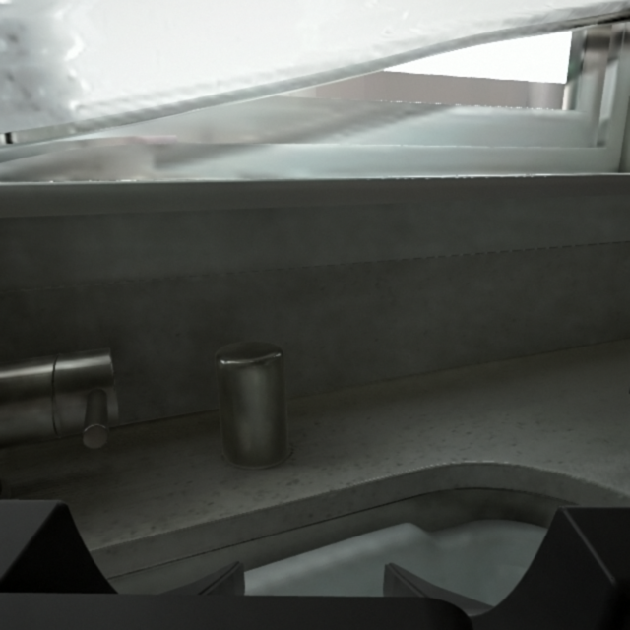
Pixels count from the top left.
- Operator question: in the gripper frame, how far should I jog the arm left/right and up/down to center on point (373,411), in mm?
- right 42 mm, then down 76 mm
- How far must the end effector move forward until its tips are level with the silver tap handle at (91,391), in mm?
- 108 mm
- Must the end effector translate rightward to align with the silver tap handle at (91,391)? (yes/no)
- no
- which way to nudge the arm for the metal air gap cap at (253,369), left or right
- left
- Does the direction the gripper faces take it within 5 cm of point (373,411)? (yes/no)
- no
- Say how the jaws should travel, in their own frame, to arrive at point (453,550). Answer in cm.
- right 8.0 cm, then down 10.5 cm, then forward 10.3 cm
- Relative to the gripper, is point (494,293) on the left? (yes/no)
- no
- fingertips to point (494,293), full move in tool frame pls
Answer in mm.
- right 160 mm, then down 21 mm, then forward 307 mm
